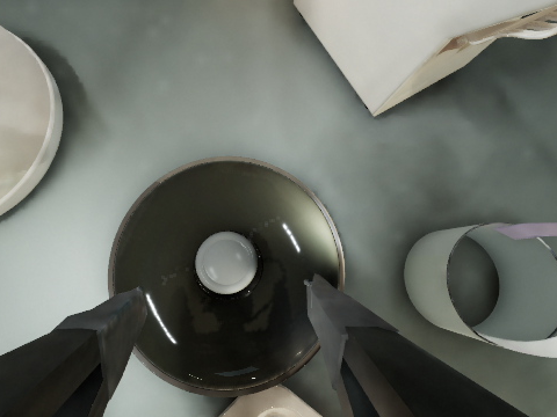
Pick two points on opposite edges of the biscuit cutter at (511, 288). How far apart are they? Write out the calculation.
Physical size ~ 5.6 cm
Endpoints: (511, 223), (511, 349)
Apparent size = 349 - 223 = 126 px
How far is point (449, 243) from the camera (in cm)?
13.5
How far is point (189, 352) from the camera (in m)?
0.130
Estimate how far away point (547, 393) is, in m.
0.153
